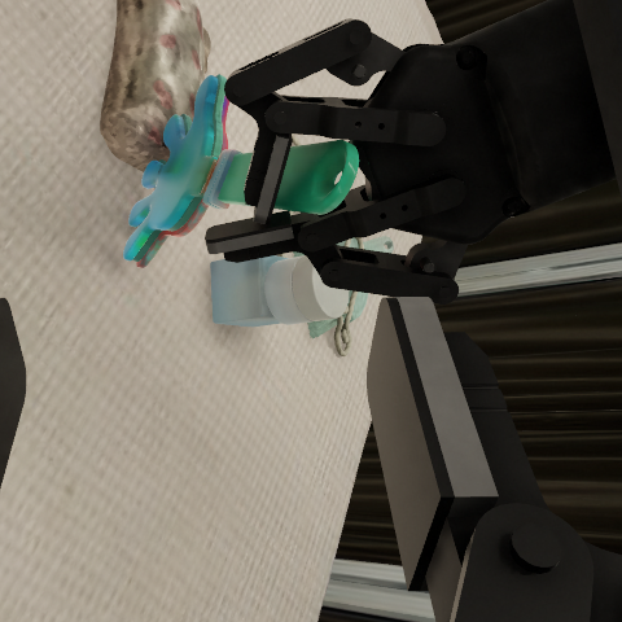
the depth at the pale round jar at (279, 306)? (in centimetres)
=> 54.7 cm
Distance from the jaw tips to the hand clapper at (178, 180) along the approach axis? (in centimetres)
=> 29.9 cm
Along the gripper's pointing direction, would the surface at (149, 106) lie beyond a 80 cm advance? True or false?
=> false
What is the separation between the fingertips and the surface at (607, 49)? (in centimetres)
=> 18.0 cm
In which direction and by how much should the end effector translate sideways to align with the hand clapper at (178, 180)? (in centimetres)
=> left by 2.2 cm
Could you tell me how far to the left or right the surface at (149, 106) is from the fingers? (in centimetres)
=> left by 4.6 cm
